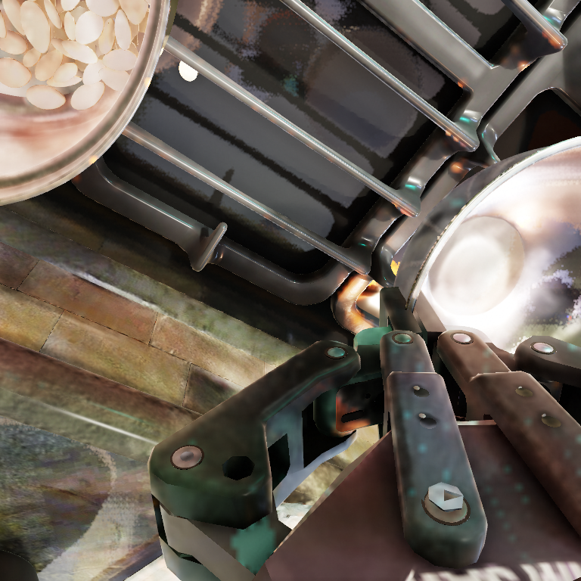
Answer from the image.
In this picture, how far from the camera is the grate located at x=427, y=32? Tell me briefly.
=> It's about 0.266 metres away.
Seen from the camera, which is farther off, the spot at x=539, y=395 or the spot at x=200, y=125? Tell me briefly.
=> Looks like the spot at x=200, y=125.
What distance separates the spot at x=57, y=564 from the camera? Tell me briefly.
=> Estimated at 0.291 metres.
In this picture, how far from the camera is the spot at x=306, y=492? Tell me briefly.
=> The camera is 0.272 metres from the spot at x=306, y=492.
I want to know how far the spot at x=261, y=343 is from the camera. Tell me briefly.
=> Estimated at 0.421 metres.
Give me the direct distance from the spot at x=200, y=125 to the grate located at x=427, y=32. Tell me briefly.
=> That's roughly 0.148 metres.
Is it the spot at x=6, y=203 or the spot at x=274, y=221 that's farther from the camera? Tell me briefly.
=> Looks like the spot at x=274, y=221.
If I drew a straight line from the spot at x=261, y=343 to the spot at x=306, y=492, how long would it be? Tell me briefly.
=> Roughly 0.168 metres in a straight line.
